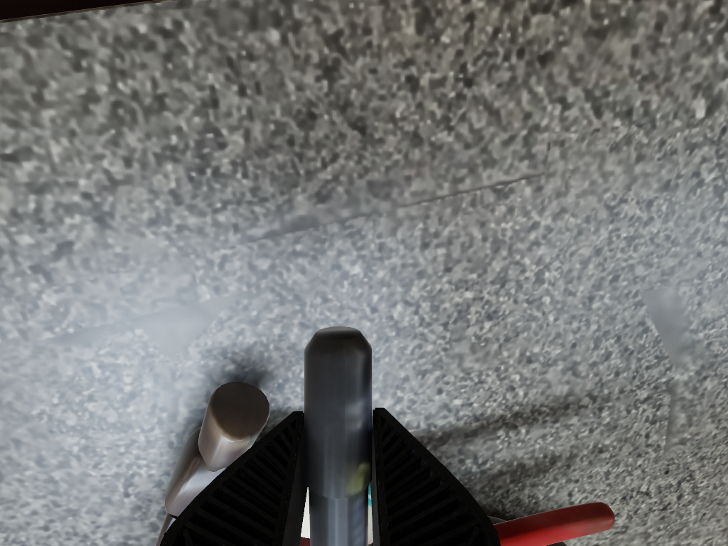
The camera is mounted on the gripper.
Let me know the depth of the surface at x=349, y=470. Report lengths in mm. approximately 129 mm
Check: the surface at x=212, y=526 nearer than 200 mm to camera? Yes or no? yes
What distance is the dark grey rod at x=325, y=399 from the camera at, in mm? approximately 125 mm
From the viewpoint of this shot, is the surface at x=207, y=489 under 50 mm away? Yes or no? no
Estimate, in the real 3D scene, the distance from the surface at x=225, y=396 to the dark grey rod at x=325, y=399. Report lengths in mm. approximately 90 mm
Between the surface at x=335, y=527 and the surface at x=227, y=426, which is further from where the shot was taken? the surface at x=227, y=426
